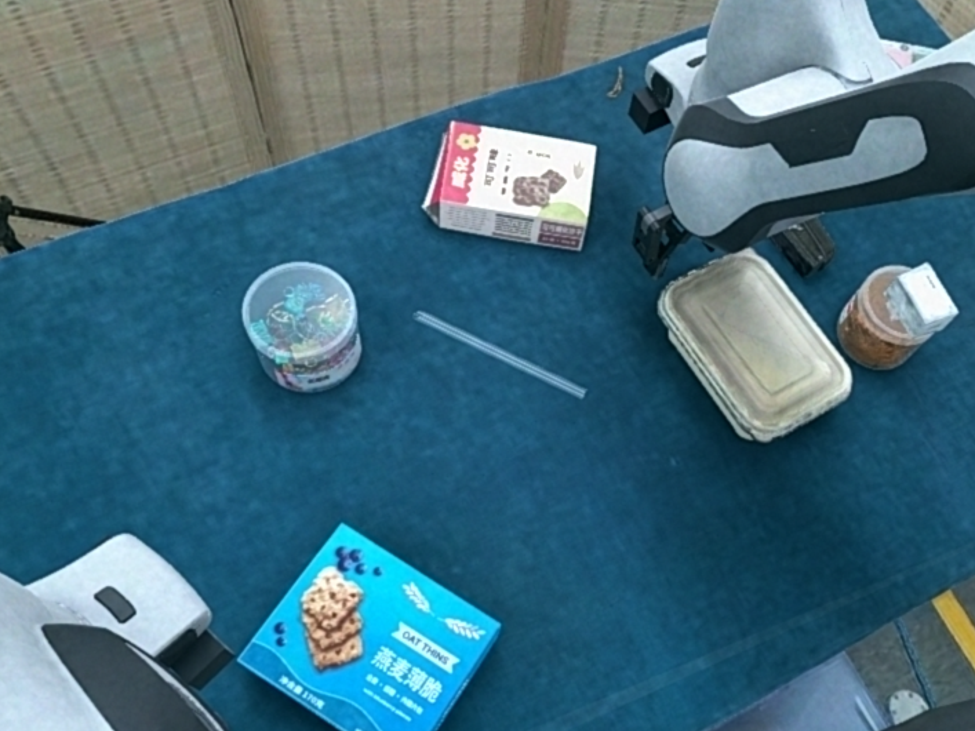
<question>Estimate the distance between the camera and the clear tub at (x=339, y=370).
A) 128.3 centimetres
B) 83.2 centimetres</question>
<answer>B</answer>
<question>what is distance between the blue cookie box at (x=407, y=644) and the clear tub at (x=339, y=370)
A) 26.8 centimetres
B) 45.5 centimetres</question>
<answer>A</answer>
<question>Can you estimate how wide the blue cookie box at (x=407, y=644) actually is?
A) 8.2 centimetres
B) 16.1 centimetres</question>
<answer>B</answer>
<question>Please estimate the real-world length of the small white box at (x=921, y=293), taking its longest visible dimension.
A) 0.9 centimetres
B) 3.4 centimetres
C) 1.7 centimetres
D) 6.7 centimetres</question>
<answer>D</answer>
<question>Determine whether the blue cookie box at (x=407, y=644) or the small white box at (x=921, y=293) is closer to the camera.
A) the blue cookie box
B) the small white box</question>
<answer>A</answer>
